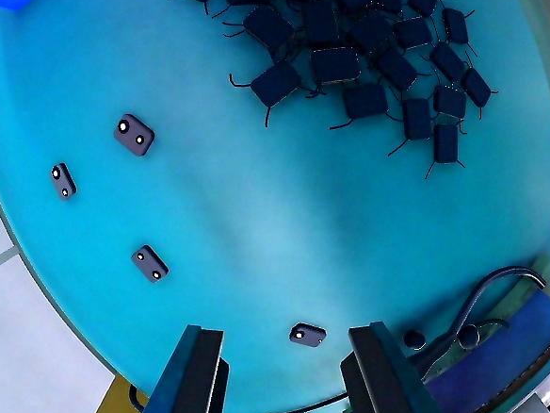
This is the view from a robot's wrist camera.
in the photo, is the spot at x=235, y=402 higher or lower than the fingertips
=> The spot at x=235, y=402 is lower in the photo.
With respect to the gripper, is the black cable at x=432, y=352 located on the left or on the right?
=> Right!
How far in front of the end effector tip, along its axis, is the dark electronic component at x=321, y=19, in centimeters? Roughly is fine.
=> Approx. 3 centimeters.
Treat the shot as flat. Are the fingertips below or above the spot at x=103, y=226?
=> In the shot, the fingertips are below the spot at x=103, y=226.
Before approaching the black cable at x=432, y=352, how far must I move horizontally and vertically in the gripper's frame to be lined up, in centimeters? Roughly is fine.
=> The sideways and vertical offset from the gripper's axis to the black cable at x=432, y=352 is 8 centimeters right and 4 centimeters down.
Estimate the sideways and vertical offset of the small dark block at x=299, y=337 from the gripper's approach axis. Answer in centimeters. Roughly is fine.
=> You'd move 1 centimeter to the right and 4 centimeters down.
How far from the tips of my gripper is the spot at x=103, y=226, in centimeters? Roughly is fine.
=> It measures 11 centimeters.
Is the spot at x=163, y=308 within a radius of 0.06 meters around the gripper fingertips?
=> no
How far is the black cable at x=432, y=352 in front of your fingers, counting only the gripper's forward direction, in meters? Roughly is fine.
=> About 0.02 meters along the axis.
